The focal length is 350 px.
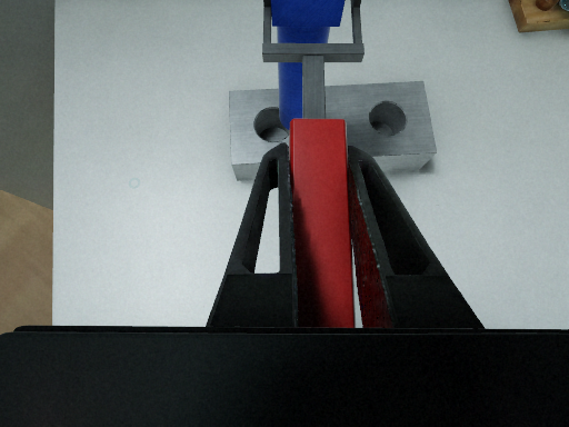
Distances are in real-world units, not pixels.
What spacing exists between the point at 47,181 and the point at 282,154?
868 mm

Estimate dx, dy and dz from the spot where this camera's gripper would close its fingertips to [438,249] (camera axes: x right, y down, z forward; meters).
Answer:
(0.110, 0.047, 0.158)

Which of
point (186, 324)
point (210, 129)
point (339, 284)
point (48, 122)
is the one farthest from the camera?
point (48, 122)

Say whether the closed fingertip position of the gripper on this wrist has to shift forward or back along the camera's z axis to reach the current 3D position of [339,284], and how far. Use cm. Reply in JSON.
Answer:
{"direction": "back", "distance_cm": 2.1}

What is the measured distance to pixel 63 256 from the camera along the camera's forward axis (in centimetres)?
27.1

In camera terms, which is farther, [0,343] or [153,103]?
[153,103]

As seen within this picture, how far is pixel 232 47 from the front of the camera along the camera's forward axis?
319mm

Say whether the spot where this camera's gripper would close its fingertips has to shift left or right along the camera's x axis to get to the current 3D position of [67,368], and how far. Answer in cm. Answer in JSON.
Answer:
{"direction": "left", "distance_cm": 4.0}

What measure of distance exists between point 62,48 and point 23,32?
16.2 centimetres

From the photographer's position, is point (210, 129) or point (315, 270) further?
point (210, 129)

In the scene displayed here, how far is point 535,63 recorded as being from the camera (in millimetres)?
319

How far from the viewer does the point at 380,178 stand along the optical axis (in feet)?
0.332

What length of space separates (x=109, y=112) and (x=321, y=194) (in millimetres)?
266

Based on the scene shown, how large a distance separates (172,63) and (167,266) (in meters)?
0.179

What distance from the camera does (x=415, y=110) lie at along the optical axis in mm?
266

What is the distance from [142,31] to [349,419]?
36.4 cm

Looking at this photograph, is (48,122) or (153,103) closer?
(153,103)

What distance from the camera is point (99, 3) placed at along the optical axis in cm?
32.9

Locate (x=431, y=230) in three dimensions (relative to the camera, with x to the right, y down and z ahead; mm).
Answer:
(117, 14, 280)

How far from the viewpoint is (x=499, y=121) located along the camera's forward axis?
305 mm

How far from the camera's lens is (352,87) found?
27.1 cm

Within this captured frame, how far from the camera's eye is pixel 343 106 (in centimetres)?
26.6

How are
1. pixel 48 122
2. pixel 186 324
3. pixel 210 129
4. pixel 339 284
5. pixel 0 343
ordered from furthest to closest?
pixel 48 122, pixel 210 129, pixel 186 324, pixel 339 284, pixel 0 343

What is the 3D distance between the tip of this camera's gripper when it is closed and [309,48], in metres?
0.045

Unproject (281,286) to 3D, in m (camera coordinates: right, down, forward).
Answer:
(-0.001, 0.015, 0.071)

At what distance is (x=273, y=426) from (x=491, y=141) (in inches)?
12.74

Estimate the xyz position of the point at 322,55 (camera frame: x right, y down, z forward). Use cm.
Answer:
(1.4, -5.9, 13.2)
